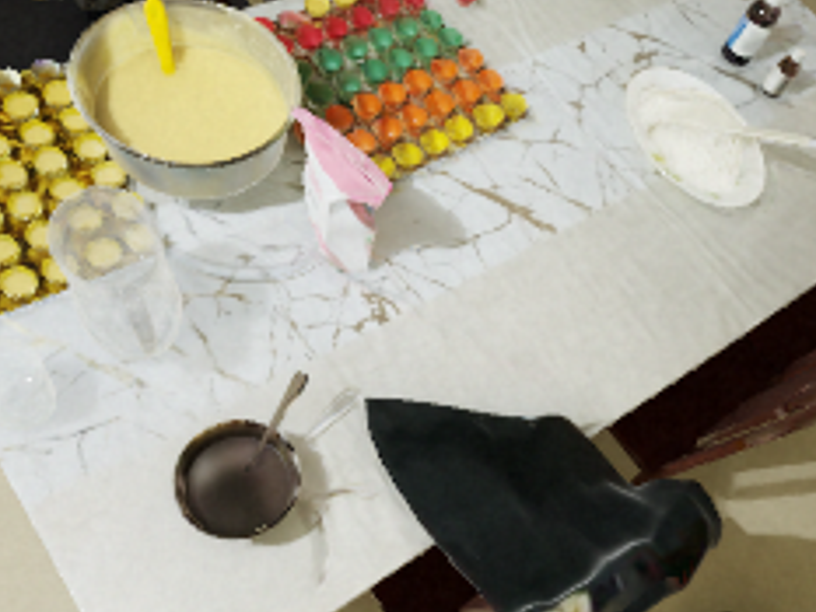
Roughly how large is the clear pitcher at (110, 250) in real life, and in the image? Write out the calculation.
Actual span: about 19.2 cm
Edge pixels: (84, 189), (155, 356)
Span in pixels = sqrt((155 - 84)^2 + (356 - 189)^2) = 181 px
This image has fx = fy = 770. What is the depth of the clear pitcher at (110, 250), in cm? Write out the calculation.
Distance = focal length * actual span / span in pixels = 770 * 19.2 / 181 = 81.7 cm
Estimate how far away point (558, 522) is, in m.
0.936
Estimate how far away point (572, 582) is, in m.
0.860
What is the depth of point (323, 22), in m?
1.222
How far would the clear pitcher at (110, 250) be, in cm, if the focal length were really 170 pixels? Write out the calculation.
Distance = focal length * actual span / span in pixels = 170 * 19.2 / 181 = 18.0 cm
